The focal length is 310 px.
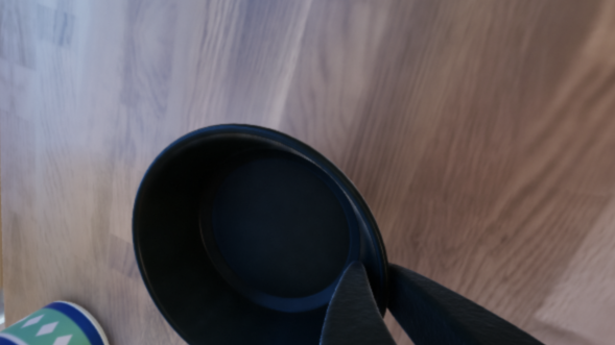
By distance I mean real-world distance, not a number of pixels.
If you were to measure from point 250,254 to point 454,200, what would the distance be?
13.2cm

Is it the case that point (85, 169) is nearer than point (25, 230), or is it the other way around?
point (85, 169)

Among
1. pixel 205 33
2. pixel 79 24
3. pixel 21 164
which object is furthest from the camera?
pixel 21 164

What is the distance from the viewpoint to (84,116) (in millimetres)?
277

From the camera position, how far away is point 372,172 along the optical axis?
0.21 m

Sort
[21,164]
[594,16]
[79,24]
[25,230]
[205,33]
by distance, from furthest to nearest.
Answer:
[25,230], [21,164], [79,24], [205,33], [594,16]

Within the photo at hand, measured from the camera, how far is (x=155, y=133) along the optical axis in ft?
0.84

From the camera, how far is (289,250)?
0.577 ft

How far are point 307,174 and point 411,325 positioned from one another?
0.270ft

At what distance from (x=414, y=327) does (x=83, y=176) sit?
0.32 m

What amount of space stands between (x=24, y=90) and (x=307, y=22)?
0.29 m

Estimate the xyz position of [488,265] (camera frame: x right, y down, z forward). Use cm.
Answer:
(11.5, 5.9, 20.0)

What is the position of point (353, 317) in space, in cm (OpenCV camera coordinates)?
(1.3, 4.0, 8.5)

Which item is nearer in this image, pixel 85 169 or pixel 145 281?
pixel 145 281

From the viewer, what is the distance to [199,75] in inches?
9.16

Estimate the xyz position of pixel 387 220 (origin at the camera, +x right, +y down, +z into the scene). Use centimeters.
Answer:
(5.5, 3.3, 21.4)

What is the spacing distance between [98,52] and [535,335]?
1.263 ft

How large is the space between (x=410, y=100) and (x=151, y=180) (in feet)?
0.50

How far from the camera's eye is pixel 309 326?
0.17 meters

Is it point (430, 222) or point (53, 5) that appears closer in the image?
point (430, 222)

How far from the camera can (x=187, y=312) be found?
16.8 centimetres

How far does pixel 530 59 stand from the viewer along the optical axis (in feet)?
0.56

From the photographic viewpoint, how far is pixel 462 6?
174mm
